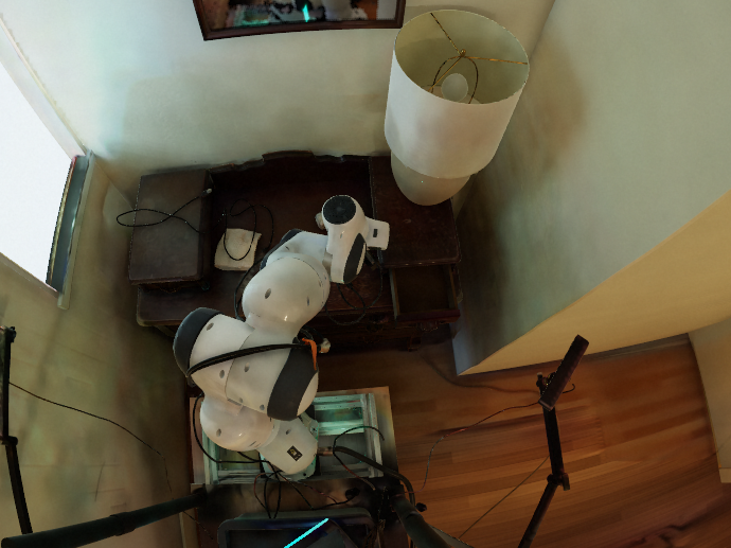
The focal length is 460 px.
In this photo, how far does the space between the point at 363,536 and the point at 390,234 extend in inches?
32.82

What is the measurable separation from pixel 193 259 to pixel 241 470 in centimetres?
62.4

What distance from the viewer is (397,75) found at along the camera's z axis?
839 mm

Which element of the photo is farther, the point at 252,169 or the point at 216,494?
the point at 252,169

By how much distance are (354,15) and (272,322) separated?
70.8 cm

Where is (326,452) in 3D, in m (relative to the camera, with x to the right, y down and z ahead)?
(-0.110, 0.476, 1.158)

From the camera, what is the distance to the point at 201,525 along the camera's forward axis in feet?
3.743

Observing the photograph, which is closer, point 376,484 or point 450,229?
point 376,484

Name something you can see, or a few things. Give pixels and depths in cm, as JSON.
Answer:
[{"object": "folded cloth", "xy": [242, 236], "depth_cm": 142.1}, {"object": "lamp", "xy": [420, 124], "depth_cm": 88.8}]

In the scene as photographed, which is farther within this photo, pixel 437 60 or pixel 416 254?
pixel 416 254

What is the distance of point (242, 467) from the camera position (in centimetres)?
121.1

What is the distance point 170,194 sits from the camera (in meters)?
1.344

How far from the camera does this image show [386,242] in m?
1.051

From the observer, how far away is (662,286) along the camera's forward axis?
37.71 inches

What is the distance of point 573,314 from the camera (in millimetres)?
1115

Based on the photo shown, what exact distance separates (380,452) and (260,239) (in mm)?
752

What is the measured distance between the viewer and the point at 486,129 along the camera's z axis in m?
0.873

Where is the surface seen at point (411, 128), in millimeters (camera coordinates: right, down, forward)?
(94, -305, 919)
